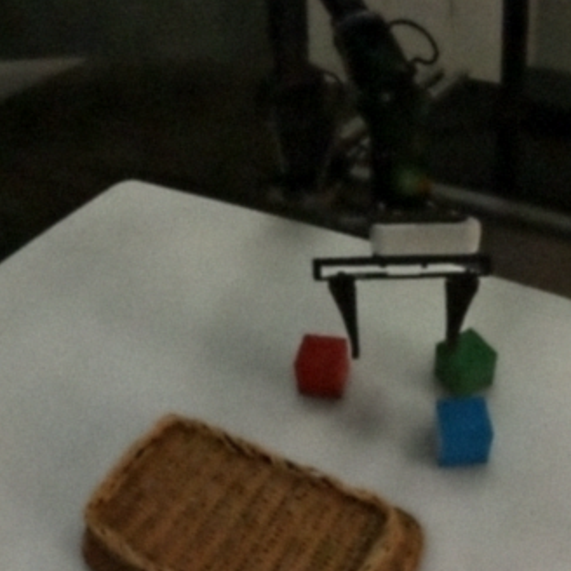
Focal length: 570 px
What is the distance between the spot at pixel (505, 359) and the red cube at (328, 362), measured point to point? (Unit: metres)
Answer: About 0.215 meters apart.
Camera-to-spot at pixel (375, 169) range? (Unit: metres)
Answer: The depth is 0.498 meters.
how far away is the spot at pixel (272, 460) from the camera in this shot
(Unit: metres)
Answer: The depth is 0.486 meters.
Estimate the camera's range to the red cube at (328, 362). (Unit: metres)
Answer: Its depth is about 0.598 meters.
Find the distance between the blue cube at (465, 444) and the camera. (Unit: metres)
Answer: Roughly 0.504 meters from the viewpoint.
